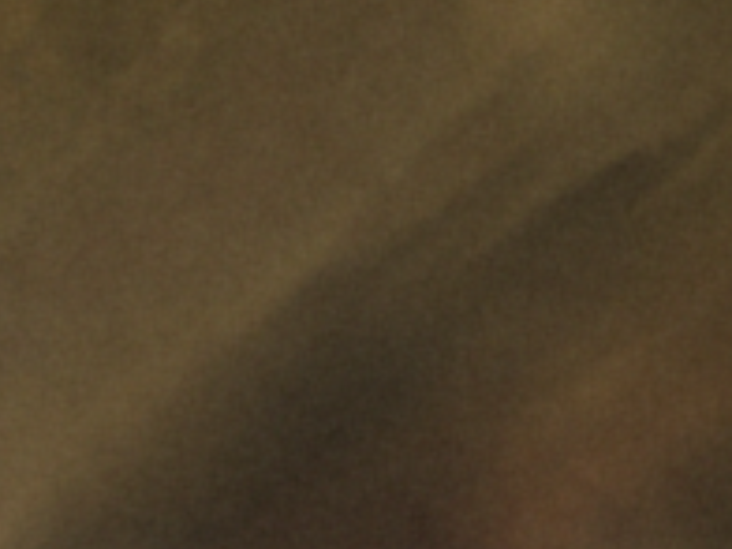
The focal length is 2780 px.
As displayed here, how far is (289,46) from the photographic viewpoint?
0.23m

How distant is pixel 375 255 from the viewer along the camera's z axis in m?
0.24

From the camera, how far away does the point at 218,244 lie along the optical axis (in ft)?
0.79

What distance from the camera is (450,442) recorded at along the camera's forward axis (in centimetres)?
25.2

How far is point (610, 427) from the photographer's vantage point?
0.828 ft

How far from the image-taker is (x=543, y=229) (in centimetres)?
24.4

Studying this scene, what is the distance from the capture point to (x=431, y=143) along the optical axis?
9.42 inches

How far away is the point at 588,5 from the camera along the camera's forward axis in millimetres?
235
